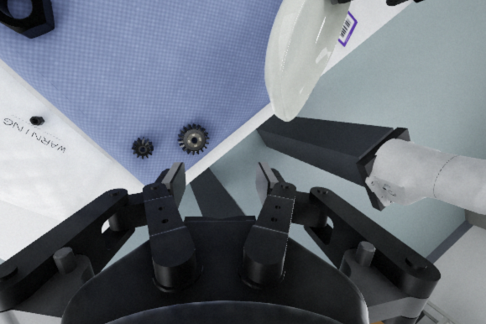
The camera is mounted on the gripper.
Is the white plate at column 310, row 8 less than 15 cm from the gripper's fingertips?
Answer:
Nope.
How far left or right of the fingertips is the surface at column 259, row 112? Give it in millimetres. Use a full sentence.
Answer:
The sideways correction needed to align the end effector with the surface at column 259, row 112 is 79 mm right.
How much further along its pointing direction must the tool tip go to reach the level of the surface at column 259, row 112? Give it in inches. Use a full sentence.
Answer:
The remaining forward travel before the fingers are even with the surface at column 259, row 112 is 11.2 in.
